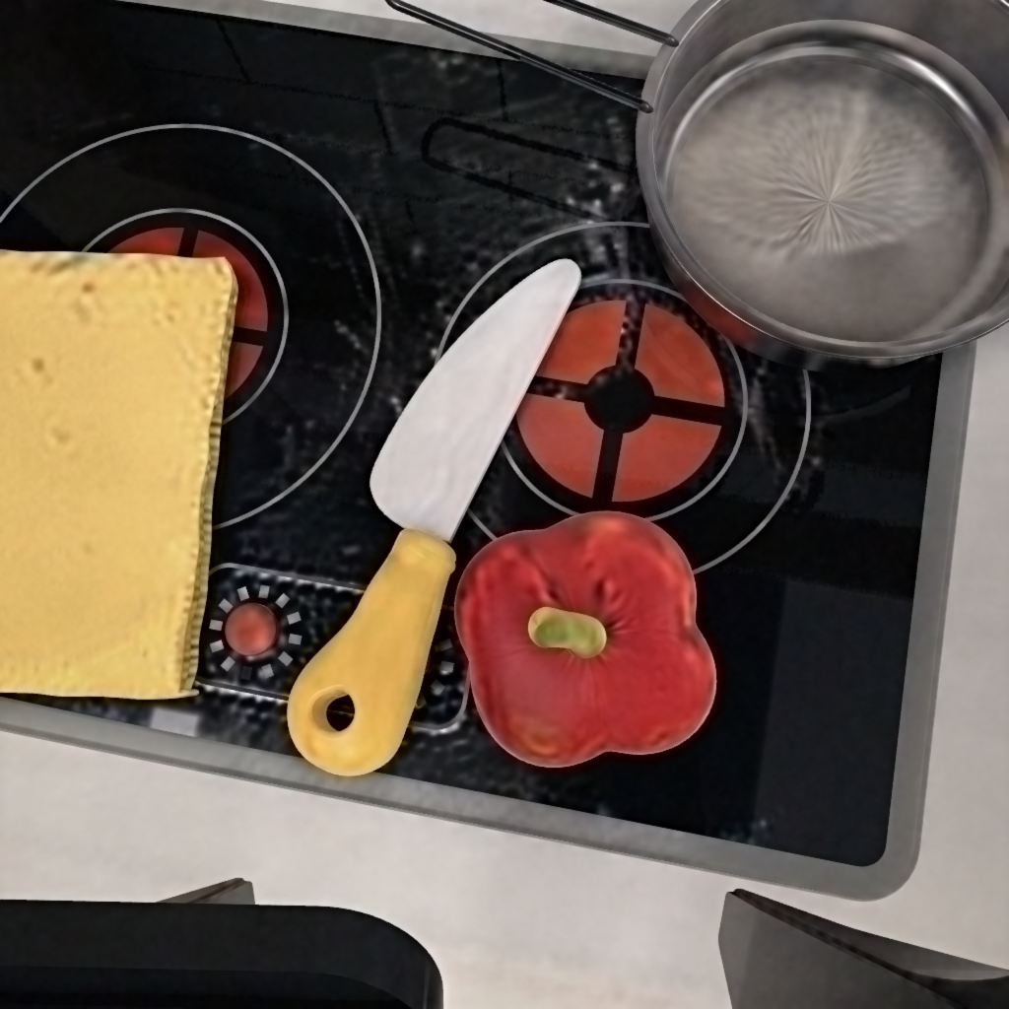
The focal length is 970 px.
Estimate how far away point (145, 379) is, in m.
0.23
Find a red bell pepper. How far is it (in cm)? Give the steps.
Location: (589, 680)
Edges: (556, 523), (610, 750)
Size in pixels = √((610 − 556)² + (750 − 523)²) = 233 px
Actual size ≈ 4.2 cm
Depth = focal length × actual size / size in pixels = 970 × 4.2 / 233 = 17.5 cm
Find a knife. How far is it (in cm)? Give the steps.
Location: (489, 392)
Edges: (323, 769), (509, 290)
Size in pixels = √((509 − 323)² + (769 − 290)²) = 514 px
Actual size ≈ 11.9 cm
Depth = focal length × actual size / size in pixels = 970 × 11.9 / 514 = 22.5 cm
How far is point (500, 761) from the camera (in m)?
0.22
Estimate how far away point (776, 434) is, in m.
0.23
